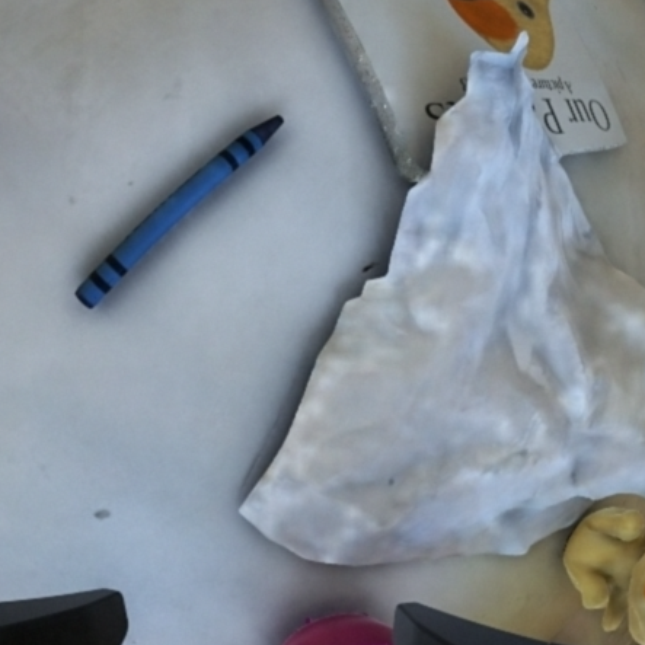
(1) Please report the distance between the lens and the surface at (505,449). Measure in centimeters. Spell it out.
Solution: thirteen centimetres
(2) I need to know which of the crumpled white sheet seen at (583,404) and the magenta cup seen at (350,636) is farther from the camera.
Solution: the crumpled white sheet
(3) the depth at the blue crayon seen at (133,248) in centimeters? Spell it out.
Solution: eleven centimetres
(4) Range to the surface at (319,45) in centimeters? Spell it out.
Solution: thirteen centimetres
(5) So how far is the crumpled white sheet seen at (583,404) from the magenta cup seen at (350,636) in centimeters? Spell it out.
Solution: twelve centimetres
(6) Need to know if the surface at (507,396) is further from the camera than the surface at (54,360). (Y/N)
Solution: Y
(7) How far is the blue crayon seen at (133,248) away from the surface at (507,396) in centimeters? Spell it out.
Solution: thirteen centimetres
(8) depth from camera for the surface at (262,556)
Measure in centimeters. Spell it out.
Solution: twelve centimetres
